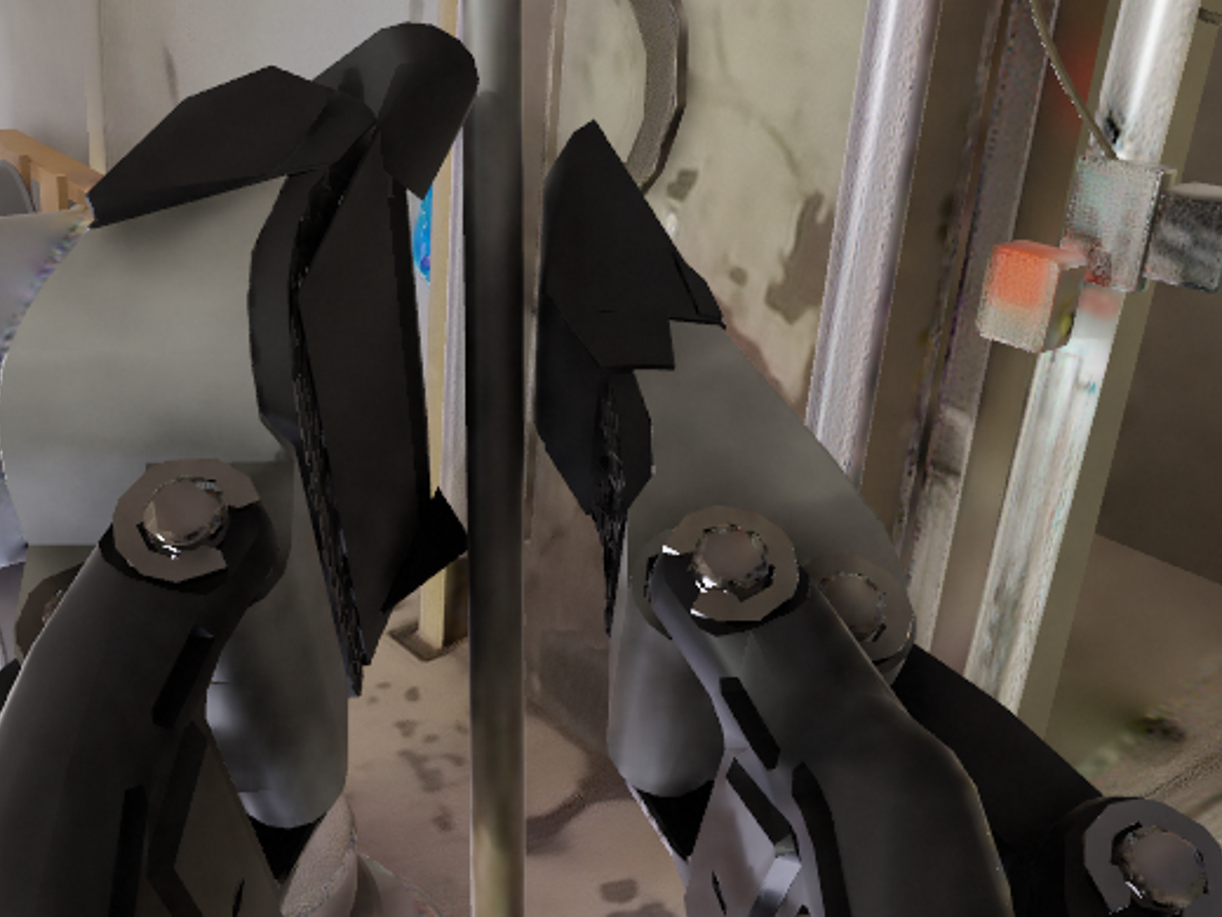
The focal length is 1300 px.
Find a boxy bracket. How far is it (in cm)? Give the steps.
Position in the image: (1122, 203)
Edges: (1049, 350), (1097, 153)
Size in the image = √((1097 − 1049)² + (350 − 153)²) = 203 px
Real size ≈ 6.6 cm
Distance = focal length × real size ÷ size in the image = 1300 × 6.6 ÷ 203 = 42.3 cm
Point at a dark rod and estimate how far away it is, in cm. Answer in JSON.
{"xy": [489, 807], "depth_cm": 12.6}
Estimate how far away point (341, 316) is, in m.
0.095
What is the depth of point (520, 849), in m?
0.128
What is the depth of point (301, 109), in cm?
9.0
